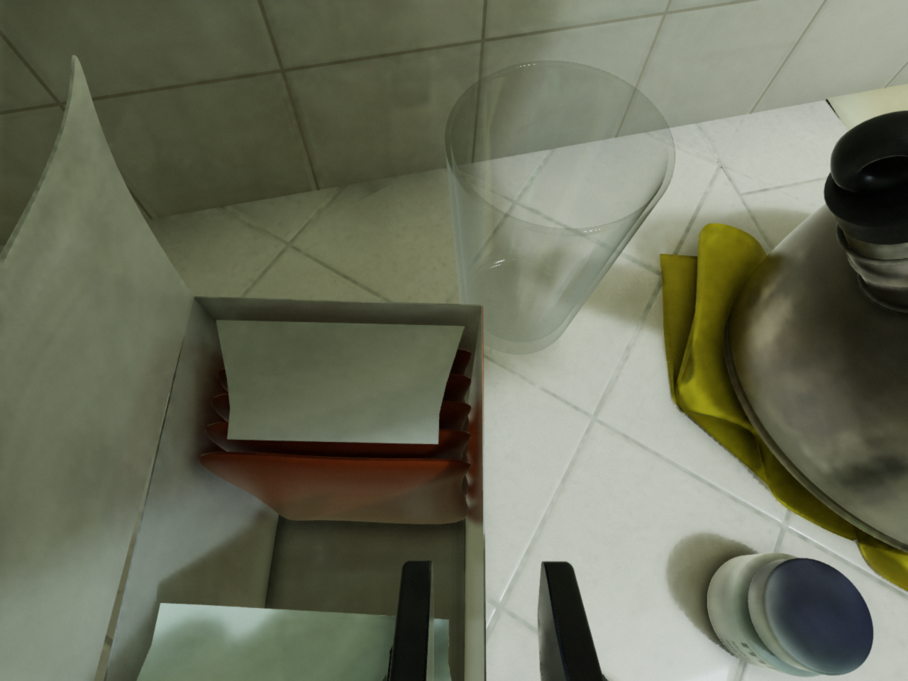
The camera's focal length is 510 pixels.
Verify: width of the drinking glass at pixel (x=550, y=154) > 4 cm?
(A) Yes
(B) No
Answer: A
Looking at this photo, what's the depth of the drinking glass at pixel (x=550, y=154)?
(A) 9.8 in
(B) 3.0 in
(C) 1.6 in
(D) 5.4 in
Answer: A
